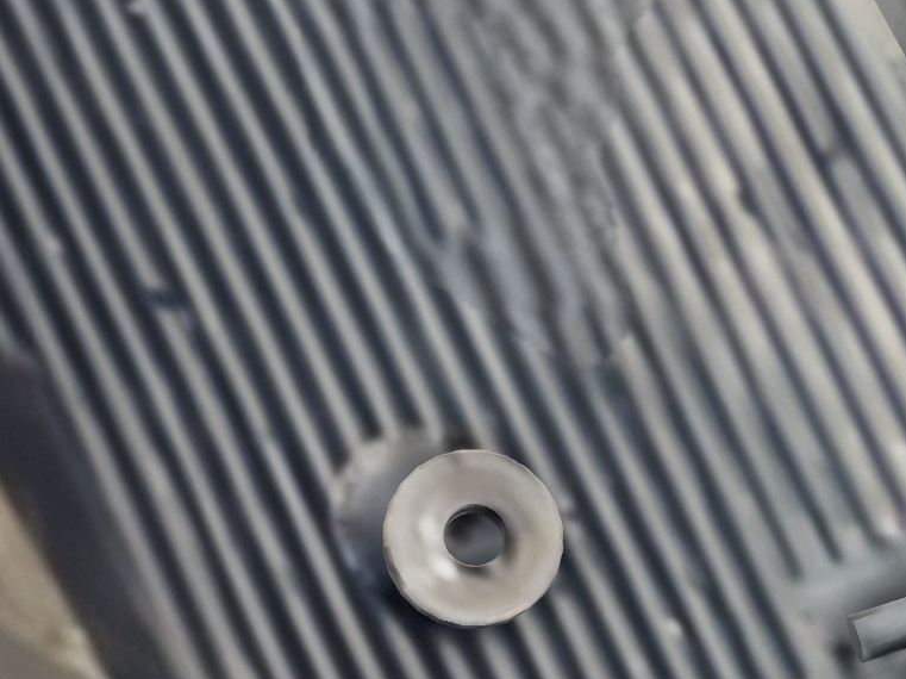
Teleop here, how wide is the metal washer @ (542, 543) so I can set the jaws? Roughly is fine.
2 cm
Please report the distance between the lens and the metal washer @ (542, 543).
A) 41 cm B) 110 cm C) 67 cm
A
